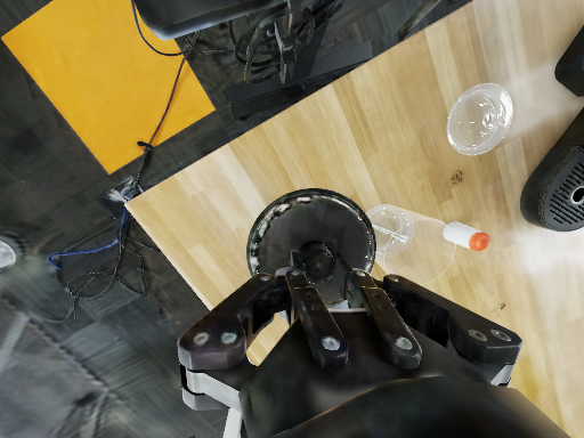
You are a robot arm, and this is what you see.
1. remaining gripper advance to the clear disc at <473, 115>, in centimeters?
12.7 centimeters.
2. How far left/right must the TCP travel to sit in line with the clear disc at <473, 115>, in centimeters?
Estimate: 23.8 centimeters right.
